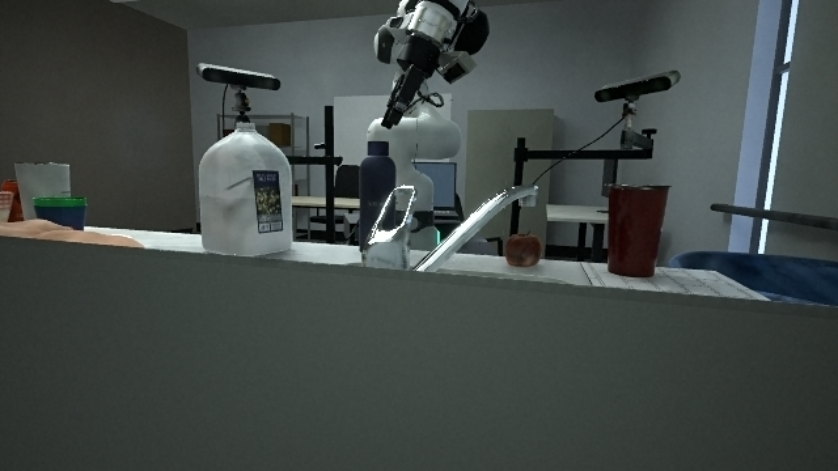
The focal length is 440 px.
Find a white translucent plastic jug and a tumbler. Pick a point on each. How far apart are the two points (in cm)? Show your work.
White translucent plastic jug: at (227, 181), depth ≈ 77.2 cm
Tumbler: at (640, 216), depth ≈ 66.5 cm
Gap across the image ≈ 68.0 cm
Depth gap = 77.2 - 66.5 = 10.7 cm
Distance = √(gap across the image² + depth gap²) = √(68.0² + 10.7²) = 68.8 cm
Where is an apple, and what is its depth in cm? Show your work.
Location: (524, 255)
Edge pixels: (505, 249), (541, 249)
Apparent span = 541 - 505 = 36 px
Physical span ≈ 6.2 cm
Distance = focal length × physical span / apparent span = 440 × 6.2 / 36 = 75.8 cm
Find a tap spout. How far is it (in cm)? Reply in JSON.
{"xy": [452, 244], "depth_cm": 45.3}
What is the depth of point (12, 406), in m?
0.330
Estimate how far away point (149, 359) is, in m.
0.287
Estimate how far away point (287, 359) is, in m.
0.257
